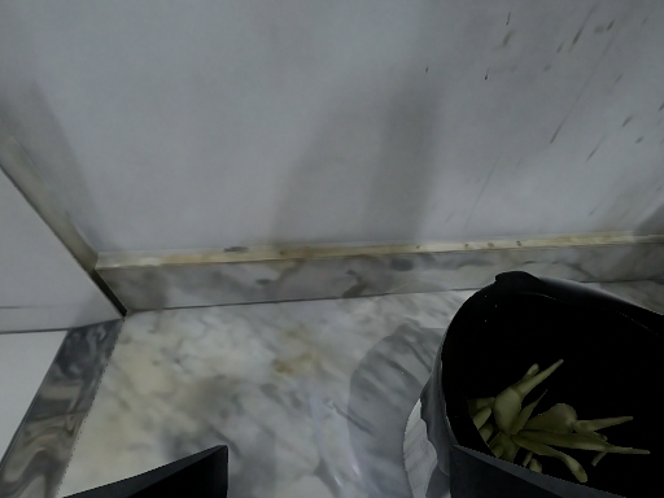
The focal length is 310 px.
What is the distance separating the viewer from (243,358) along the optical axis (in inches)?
19.53

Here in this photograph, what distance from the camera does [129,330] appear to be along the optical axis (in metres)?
0.52

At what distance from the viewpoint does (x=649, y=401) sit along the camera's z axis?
0.32 meters

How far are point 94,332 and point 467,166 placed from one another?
2.114 feet

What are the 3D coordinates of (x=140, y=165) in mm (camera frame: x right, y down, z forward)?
(-230, -101, 375)

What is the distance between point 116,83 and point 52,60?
5.1 cm

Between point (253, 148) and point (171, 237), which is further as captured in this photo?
point (171, 237)

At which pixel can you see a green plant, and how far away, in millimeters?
(553, 428), 325 millimeters

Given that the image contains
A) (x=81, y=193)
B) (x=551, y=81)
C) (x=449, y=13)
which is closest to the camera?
(x=449, y=13)

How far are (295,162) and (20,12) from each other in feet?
0.88

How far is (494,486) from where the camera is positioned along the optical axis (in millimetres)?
65

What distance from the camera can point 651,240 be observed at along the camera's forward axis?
57.0 cm

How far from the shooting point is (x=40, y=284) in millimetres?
451

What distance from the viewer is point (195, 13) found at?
275mm

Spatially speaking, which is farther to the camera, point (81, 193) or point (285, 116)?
point (81, 193)

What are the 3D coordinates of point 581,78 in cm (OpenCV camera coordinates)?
(28.5, -19.4, 35.5)

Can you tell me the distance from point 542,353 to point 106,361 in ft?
2.03

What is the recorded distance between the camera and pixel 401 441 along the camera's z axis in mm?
429
